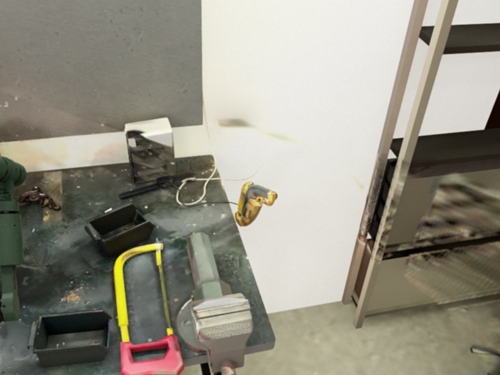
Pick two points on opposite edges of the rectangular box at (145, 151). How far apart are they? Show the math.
True size ≈ 14.4 cm
Edges: (127, 154), (174, 147)
Size in the image = sqrt((174 - 127)^2 + (154 - 147)^2) = 48 px
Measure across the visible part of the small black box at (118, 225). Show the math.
True size ≈ 12.3 cm
Edges: (111, 209), (129, 248)
Size in the image = sqrt((129 - 111)^2 + (248 - 209)^2) = 43 px
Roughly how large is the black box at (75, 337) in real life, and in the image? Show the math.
True size ≈ 17.9 cm
Edges: (27, 342), (109, 334)
Size in the image = sqrt((109 - 27)^2 + (342 - 334)^2) = 82 px
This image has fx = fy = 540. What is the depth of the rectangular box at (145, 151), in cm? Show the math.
Distance = focal length * true size / size in the image = 540 * 14.4 / 48 = 162.0 cm
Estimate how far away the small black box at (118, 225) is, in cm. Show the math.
Distance = focal length * true size / size in the image = 540 * 12.3 / 43 = 154.5 cm
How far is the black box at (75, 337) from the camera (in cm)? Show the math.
Distance = focal length * true size / size in the image = 540 * 17.9 / 82 = 117.9 cm
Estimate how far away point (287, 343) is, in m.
2.549
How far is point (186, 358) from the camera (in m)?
1.283
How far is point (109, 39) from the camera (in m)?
1.566
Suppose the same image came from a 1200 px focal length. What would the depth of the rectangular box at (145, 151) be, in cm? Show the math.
Distance = focal length * true size / size in the image = 1200 * 14.4 / 48 = 360.0 cm
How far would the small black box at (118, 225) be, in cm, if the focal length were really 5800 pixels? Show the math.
Distance = focal length * true size / size in the image = 5800 * 12.3 / 43 = 1659.1 cm
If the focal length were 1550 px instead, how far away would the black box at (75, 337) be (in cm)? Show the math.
Distance = focal length * true size / size in the image = 1550 * 17.9 / 82 = 338.4 cm
